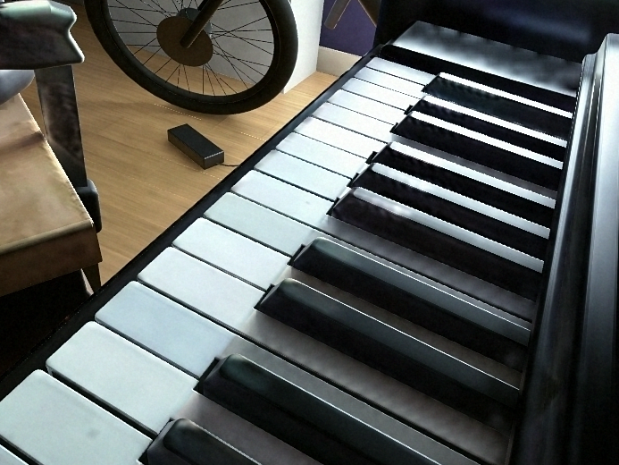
the bicycle near [174, 37] depth value ... 153 centimetres.
more distant of the spot at pixel [68, 11] / the spot at pixel [577, 452] ... The spot at pixel [68, 11].
estimated 3D distance, the spot at pixel [424, 44] to the bicycle near [174, 37] ... 130 centimetres.
nearest pick (the spot at pixel [571, 455], the spot at pixel [330, 337]) ... The spot at pixel [571, 455].
true distance the spot at pixel [68, 11] to the spot at pixel [577, 452] ... 28 centimetres.
closer to viewer the spot at pixel [446, 51] vs the spot at pixel [154, 443] ... The spot at pixel [154, 443].
the spot at pixel [424, 44] camera range ... 41 centimetres.
